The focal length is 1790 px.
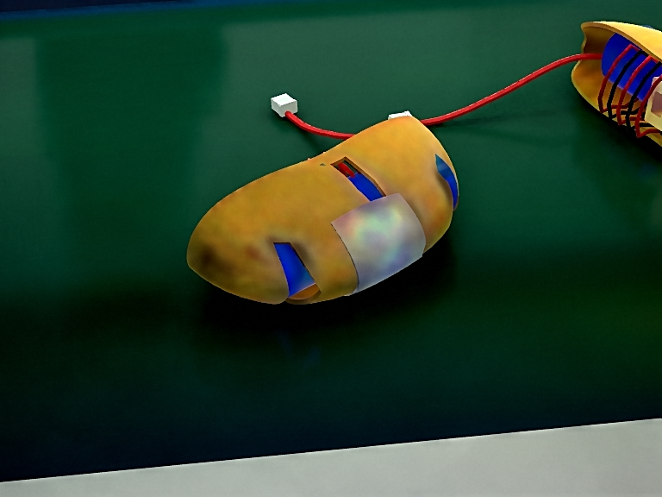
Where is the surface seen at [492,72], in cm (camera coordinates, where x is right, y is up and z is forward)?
(5.5, 6.0, 61.4)

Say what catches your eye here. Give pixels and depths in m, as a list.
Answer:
- yellow shell [283,232]: 0.479 m
- lead plug [285,99]: 0.587 m

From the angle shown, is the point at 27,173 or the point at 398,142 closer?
the point at 398,142

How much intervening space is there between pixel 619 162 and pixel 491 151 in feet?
0.131

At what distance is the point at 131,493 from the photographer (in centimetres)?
41.1

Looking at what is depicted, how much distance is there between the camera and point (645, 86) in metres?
0.572

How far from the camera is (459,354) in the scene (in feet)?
1.558

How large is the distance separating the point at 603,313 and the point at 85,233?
15.3cm

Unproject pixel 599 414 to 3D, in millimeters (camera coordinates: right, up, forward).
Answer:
(68, -42, 453)

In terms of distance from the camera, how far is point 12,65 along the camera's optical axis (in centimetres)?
61.9

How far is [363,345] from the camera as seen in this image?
478mm

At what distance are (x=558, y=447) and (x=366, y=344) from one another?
7.3 cm

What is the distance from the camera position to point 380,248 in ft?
1.604

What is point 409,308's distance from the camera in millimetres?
493

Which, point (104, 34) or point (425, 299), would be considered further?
point (104, 34)

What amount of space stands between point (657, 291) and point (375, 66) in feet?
0.519

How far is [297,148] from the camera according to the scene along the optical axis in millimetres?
569

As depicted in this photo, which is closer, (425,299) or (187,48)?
(425,299)
